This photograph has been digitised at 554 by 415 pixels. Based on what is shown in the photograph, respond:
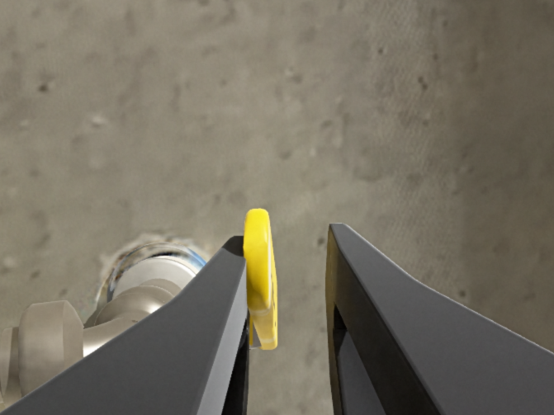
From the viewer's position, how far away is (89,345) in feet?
0.519

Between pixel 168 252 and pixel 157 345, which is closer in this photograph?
pixel 157 345

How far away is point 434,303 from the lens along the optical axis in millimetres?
76

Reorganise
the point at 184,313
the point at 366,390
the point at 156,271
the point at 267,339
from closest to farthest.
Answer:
the point at 184,313
the point at 366,390
the point at 267,339
the point at 156,271

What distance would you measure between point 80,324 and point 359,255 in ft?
0.291

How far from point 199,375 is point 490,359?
0.085 ft

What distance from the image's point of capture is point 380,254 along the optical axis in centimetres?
9.6

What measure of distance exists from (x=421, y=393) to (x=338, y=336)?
2.03 inches

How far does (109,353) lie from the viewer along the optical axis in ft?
0.226

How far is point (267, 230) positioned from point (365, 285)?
27 millimetres

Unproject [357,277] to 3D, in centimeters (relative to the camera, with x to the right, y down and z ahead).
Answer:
(1.0, 0.9, 8.6)

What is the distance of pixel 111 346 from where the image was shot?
71mm

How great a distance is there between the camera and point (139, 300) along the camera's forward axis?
7.06 inches

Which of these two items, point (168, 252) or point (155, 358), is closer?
point (155, 358)

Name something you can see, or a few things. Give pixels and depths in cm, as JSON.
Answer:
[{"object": "yellow tap handle", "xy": [257, 281], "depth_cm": 10.4}]

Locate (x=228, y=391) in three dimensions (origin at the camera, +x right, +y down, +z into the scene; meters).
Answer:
(-0.007, 0.028, 0.106)

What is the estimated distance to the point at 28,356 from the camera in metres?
0.147

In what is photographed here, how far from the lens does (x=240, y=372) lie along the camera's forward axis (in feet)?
0.353
